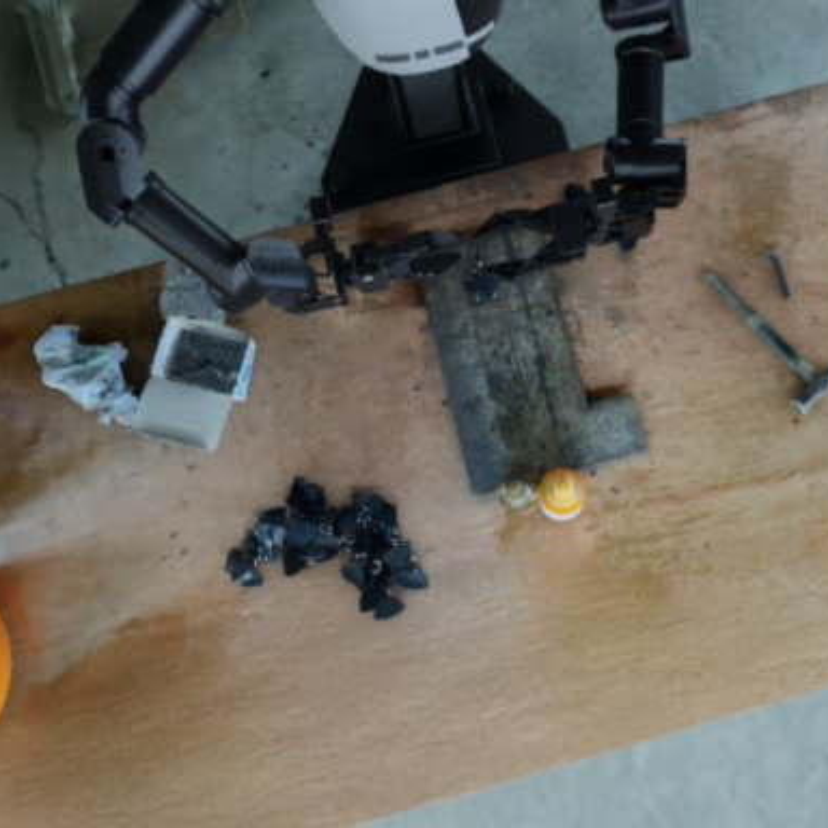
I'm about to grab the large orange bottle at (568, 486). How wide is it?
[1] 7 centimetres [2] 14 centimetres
[1]

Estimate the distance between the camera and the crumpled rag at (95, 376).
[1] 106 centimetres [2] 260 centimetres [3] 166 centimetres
[3]

